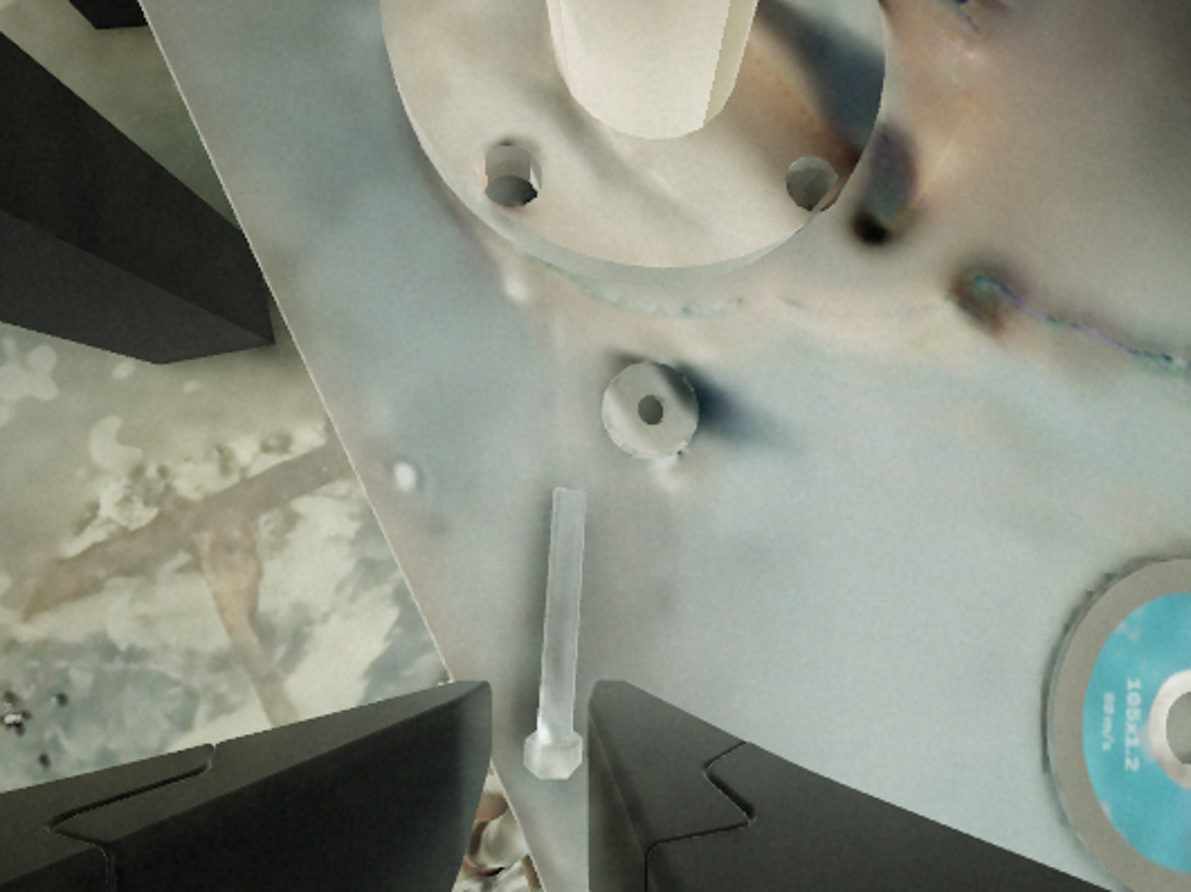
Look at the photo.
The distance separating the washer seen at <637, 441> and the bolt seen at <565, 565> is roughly 2.6 centimeters.
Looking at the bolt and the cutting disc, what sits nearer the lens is the bolt.
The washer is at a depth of 10.9 centimeters.
